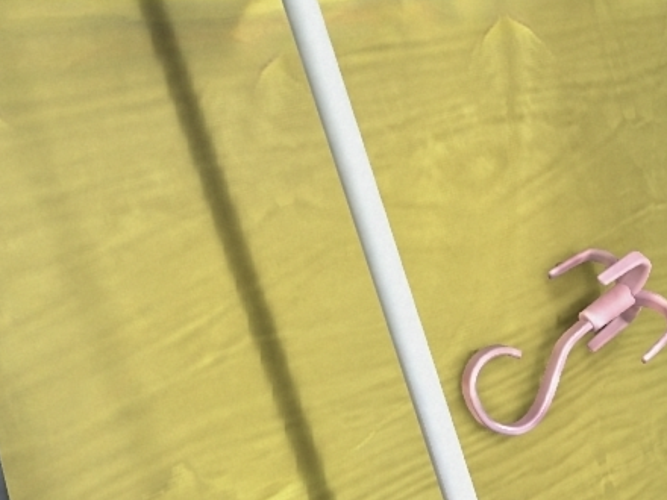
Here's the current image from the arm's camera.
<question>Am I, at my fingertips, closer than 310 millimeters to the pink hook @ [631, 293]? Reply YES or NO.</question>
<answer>NO</answer>
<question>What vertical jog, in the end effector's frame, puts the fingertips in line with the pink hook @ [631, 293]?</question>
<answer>down: 0.189 meters</answer>
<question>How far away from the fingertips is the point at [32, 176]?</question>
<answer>0.315 meters</answer>
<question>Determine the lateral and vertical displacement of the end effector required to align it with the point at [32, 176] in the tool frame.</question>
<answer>left: 0.133 meters / down: 0.091 meters</answer>
